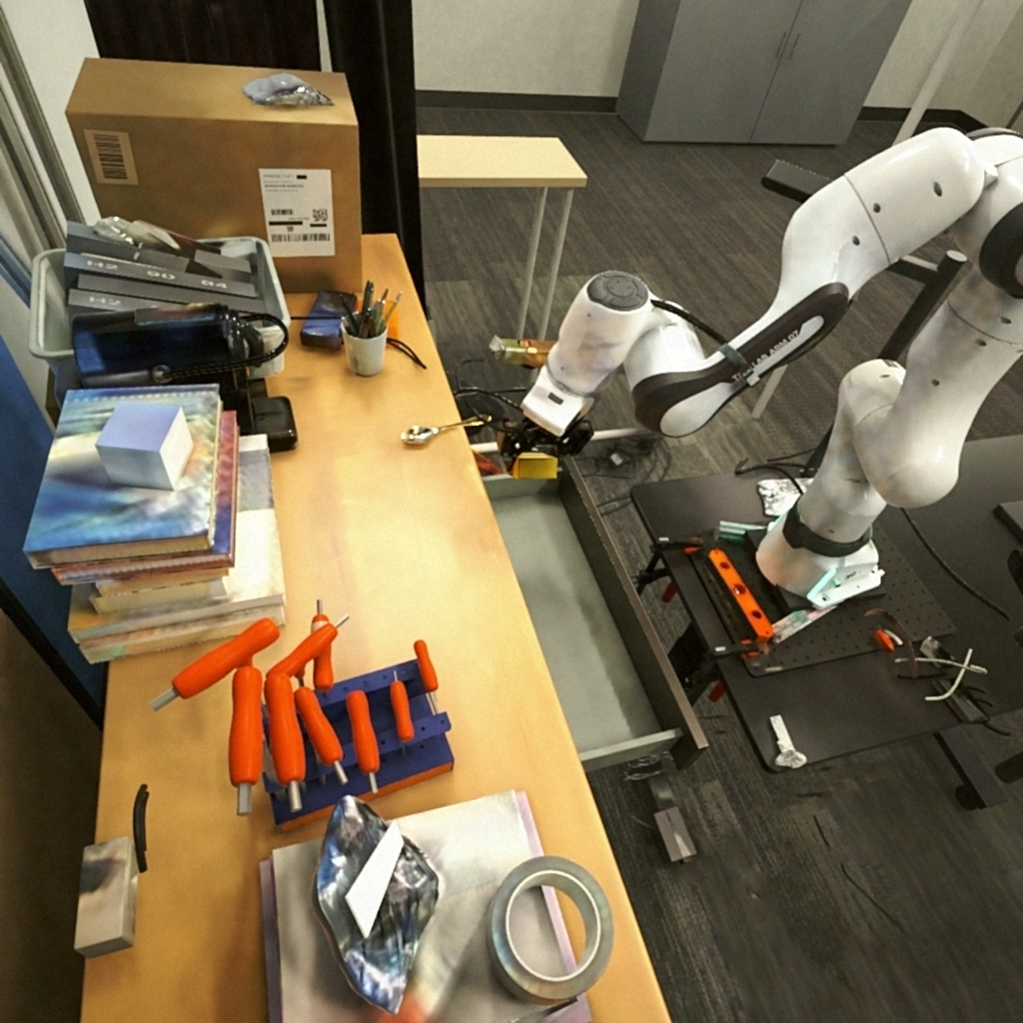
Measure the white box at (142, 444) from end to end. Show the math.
True size ≈ 10.1 cm
Edges: (96, 440), (191, 450)
Size in pixels = sqrt((191 - 96)^2 + (450 - 440)^2) = 96 px
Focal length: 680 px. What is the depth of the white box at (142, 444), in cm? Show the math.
Depth = focal length * true size / size in pixels = 680 * 10.1 / 96 = 71.5 cm
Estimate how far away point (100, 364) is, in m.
0.84
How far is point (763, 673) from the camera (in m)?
1.13
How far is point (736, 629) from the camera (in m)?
1.18
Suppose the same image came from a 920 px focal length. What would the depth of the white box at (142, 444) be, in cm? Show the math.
Depth = focal length * true size / size in pixels = 920 * 10.1 / 96 = 96.8 cm
